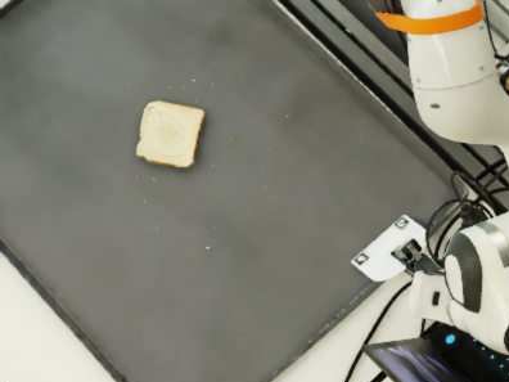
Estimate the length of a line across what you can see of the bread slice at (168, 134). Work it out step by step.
Real span ≈ 6.7 cm
Opposite edges: (144, 130), (183, 137)
Span in pixels = √((183 - 144)² + (137 - 130)²) = 40 px
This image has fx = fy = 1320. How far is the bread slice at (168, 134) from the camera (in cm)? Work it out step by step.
Distance from the camera = focal length × real span / span in pixels = 1320 × 6.7 / 40 = 221.1 cm
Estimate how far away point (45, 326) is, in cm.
209.6
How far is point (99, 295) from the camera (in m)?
2.107
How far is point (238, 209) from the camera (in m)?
2.149
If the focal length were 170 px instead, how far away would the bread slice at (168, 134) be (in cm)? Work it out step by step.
Distance from the camera = focal length × real span / span in pixels = 170 × 6.7 / 40 = 28.5 cm
